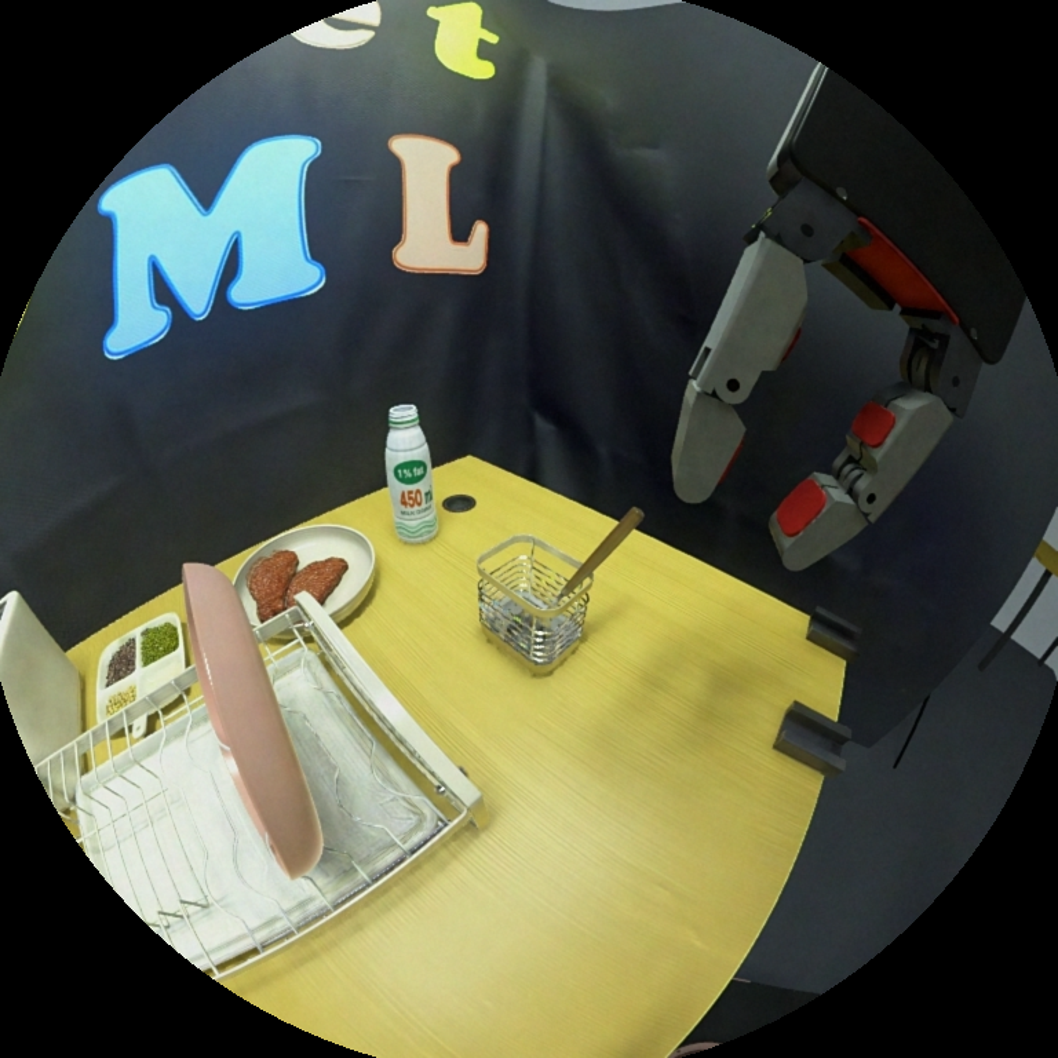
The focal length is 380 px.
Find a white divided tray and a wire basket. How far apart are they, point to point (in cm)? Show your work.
White divided tray: pixel (160, 667), depth ≈ 28.5 cm
Wire basket: pixel (543, 663), depth ≈ 37.0 cm
Gap in the image plane ≈ 46.9 cm
Depth gap = 37.0 - 28.5 = 8.5 cm
Straight-line distance = sqrt(gap in the image plane^2 + depth gap^2) = sqrt(46.9^2 + 8.5^2) = 47.7 cm
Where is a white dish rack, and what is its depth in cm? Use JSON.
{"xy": [389, 710], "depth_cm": 19.7}
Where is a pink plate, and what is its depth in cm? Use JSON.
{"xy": [222, 610], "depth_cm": 13.4}
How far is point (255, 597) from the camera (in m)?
0.405
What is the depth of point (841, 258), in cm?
10.5
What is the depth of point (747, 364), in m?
0.125
